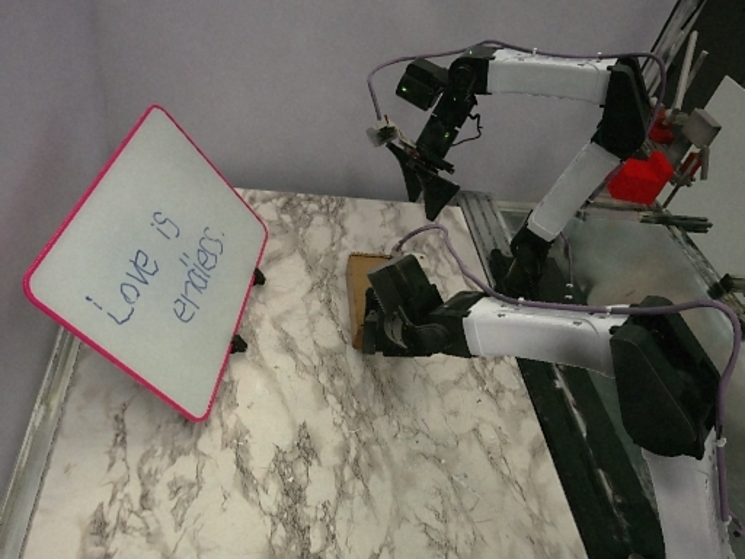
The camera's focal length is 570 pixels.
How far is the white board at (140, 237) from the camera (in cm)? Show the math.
Actual size ~ 29.9 cm
Edge pixels: (83, 195), (242, 312)
Apparent size = sqrt((242 - 83)**2 + (312 - 195)**2) = 197 px
Depth = focal length * actual size / apparent size = 570 * 29.9 / 197 = 86.5 cm
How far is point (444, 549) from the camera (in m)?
0.75
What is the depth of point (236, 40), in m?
1.02
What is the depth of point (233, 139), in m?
1.17
